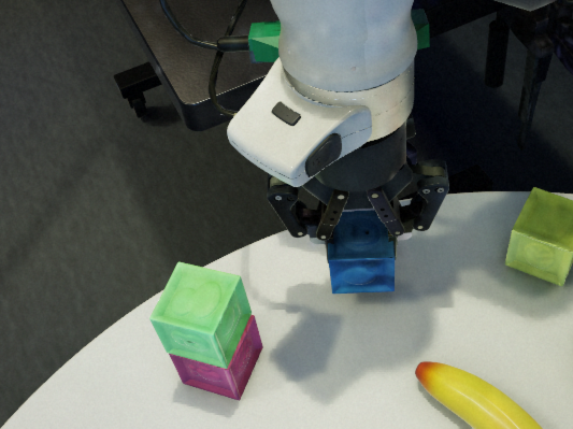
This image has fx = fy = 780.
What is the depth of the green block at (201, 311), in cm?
63.6
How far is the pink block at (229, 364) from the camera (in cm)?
65.6
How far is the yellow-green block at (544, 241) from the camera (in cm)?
67.9
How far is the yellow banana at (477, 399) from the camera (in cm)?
60.3
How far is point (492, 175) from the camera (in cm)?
173.5
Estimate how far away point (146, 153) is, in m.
1.88
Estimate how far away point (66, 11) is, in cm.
227.7
